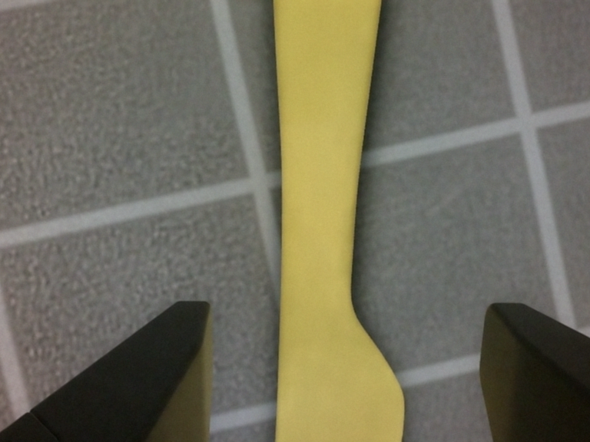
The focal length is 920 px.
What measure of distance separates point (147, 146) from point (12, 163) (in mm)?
23

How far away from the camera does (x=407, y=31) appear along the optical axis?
158mm

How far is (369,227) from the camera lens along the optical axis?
159 millimetres

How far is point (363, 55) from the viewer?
15.2cm

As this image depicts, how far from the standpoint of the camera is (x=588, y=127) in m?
0.161

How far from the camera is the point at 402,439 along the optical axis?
16.0 cm

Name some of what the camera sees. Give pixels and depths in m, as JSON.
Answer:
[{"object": "yellow knife", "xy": [333, 404], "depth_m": 0.155}]

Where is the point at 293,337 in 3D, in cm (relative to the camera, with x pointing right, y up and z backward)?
(0.0, -1.9, -15.3)

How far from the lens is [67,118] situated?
154 millimetres

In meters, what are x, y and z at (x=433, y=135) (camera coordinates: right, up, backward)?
(0.024, 0.015, -0.159)

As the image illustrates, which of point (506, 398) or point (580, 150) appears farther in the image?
point (580, 150)

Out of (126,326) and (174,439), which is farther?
(126,326)

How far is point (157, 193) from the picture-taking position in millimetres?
156

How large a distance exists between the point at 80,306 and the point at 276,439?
0.132 feet

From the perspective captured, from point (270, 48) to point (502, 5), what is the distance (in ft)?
0.135

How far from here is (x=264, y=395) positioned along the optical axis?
0.519 feet
